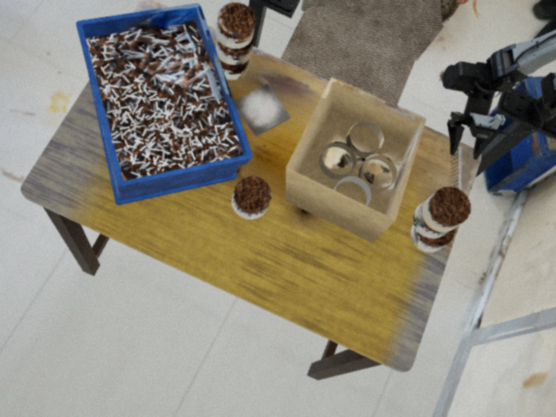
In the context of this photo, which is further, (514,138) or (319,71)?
(319,71)

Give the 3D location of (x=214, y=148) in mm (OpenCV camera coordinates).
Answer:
(-142, -132, 1373)

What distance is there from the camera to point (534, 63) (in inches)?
53.59

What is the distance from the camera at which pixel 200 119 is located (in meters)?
1.39

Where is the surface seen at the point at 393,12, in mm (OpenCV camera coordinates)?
(379, -645, 2046)

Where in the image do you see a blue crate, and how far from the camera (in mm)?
[148, 183], 1315 mm

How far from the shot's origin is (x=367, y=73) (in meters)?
2.05

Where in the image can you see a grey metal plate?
(265, 103)

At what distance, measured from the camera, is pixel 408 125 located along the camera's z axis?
4.793ft

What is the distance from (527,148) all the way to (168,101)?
156.5 centimetres

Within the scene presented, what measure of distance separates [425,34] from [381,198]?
810 mm

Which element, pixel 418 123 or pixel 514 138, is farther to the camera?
pixel 514 138

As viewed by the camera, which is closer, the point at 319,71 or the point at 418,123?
the point at 418,123

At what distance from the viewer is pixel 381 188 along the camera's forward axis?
144.6 centimetres

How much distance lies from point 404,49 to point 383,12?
14.3 cm

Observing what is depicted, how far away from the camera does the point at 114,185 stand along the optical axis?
1409mm

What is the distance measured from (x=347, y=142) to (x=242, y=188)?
28.4 centimetres

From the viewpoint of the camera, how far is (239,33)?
4.571 feet

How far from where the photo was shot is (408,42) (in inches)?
82.55
